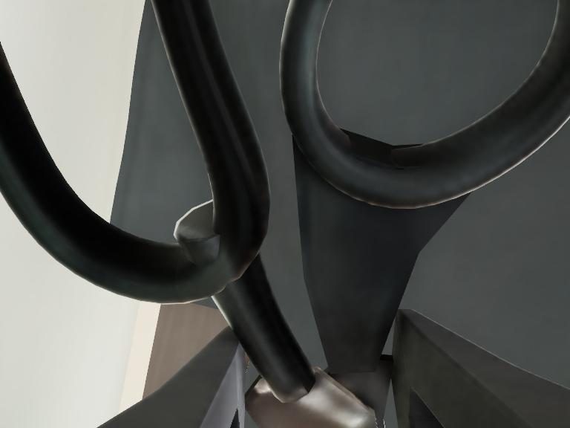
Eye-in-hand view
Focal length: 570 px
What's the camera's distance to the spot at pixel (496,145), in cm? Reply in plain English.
The camera sees the spot at pixel (496,145) at a depth of 7.3 cm.
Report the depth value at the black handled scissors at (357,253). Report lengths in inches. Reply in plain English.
The z-distance from the camera to the black handled scissors at (357,253) is 3.3 in.
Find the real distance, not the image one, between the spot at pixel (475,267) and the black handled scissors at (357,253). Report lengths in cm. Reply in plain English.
From the spot at pixel (475,267) to the black handled scissors at (357,253) it is 9.9 cm.
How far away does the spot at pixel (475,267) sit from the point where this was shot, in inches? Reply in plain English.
From the viewpoint of this photo, the spot at pixel (475,267) is 6.7 in away.
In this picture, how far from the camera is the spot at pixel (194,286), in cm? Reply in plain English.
The spot at pixel (194,286) has a depth from the camera of 8.0 cm.
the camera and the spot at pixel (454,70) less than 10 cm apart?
Nope.
